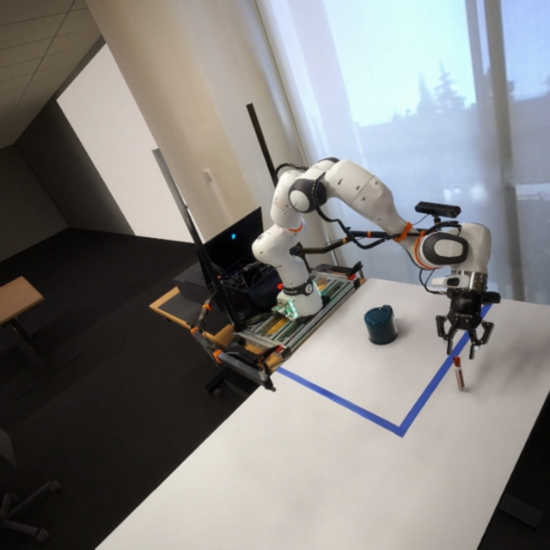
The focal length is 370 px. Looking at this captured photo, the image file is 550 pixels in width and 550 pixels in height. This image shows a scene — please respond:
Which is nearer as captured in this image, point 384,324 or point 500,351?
point 500,351

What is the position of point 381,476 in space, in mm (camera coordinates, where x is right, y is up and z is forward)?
(257, -489, 895)

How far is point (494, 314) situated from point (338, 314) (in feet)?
1.81

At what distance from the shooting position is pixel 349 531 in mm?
818

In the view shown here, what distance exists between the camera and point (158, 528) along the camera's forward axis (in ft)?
3.25

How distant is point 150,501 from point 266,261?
0.82 metres

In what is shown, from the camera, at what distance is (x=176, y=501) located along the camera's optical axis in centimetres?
103.9

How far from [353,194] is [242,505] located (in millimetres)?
871

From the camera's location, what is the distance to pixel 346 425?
1.05 meters

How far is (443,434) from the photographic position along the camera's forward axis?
3.048 ft

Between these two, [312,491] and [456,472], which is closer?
[456,472]

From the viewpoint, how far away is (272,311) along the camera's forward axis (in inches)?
60.22

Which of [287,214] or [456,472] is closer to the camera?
[456,472]

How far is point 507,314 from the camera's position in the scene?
1.19 meters

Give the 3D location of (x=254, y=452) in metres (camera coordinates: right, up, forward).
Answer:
(-0.059, -0.522, 1.085)

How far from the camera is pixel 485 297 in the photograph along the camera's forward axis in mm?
1016

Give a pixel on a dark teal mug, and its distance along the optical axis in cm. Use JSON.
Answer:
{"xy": [375, 327], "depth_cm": 124.1}

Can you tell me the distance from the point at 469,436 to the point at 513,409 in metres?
0.13
